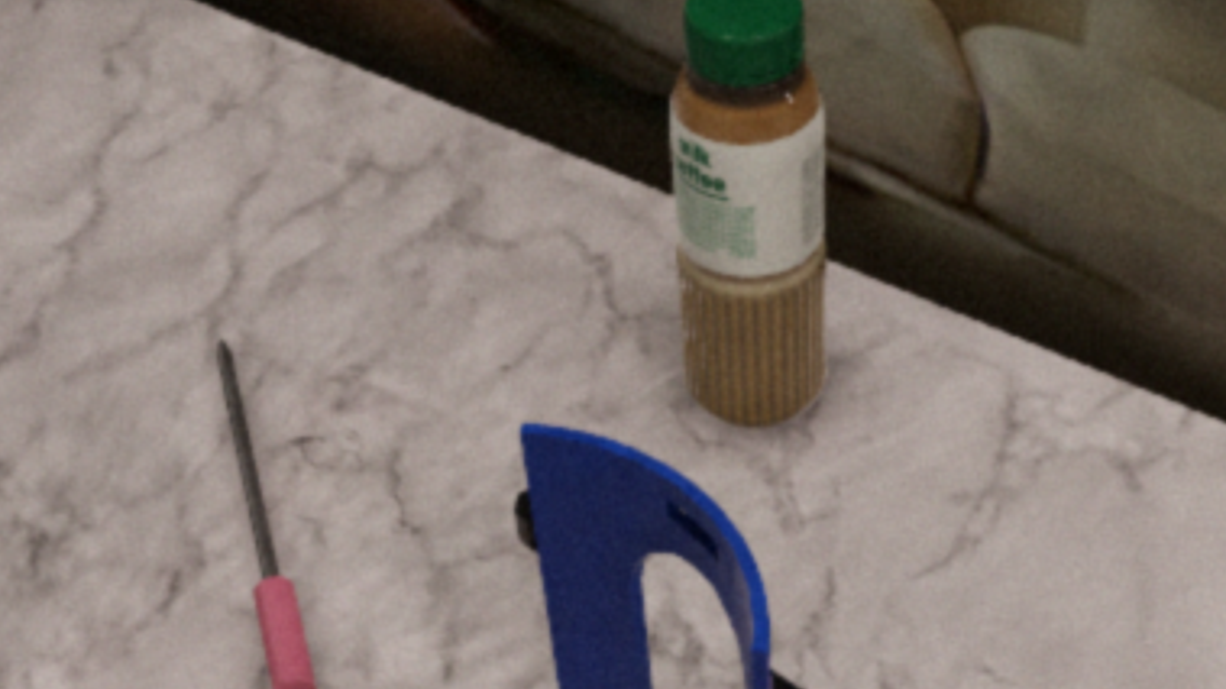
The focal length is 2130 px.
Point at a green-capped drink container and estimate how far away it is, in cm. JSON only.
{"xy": [739, 53], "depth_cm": 68.0}
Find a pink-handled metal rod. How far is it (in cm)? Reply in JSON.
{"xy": [276, 606], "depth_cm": 73.1}
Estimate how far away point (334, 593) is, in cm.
75.4
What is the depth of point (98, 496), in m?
0.788
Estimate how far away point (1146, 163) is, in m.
0.990
